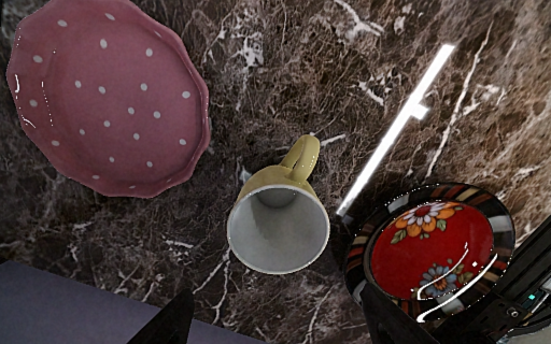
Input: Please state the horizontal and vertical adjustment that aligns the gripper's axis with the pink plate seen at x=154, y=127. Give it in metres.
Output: The gripper should go 0.138 m to the left and 0.060 m up.
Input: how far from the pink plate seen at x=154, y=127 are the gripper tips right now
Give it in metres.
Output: 0.214 m from the fingertips.
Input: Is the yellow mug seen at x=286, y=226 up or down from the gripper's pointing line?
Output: Shift down.
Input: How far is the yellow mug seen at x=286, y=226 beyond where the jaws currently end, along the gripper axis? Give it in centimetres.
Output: Roughly 11.1 cm ahead of the tips.
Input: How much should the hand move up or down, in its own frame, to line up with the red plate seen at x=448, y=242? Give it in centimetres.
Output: The gripper should go 9.2 cm down.
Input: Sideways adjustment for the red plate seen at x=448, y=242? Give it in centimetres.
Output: Just about 23.7 cm to the right.
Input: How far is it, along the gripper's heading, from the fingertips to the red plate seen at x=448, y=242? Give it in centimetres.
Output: Estimated 13.6 cm.
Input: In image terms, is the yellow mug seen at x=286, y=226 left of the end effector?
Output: no
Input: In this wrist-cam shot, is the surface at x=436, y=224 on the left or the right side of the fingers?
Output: Easy: right.
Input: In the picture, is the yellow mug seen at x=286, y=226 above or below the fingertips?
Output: In the picture, the yellow mug seen at x=286, y=226 is above the fingertips.
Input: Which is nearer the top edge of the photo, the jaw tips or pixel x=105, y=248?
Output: Pixel x=105, y=248 is closer to the top edge than the jaw tips.
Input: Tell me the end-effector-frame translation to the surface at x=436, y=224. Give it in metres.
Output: Using the gripper's own axes, the move from the fingertips to the surface at x=436, y=224 is 0.213 m to the right, 0.064 m down and 0.138 m forward.
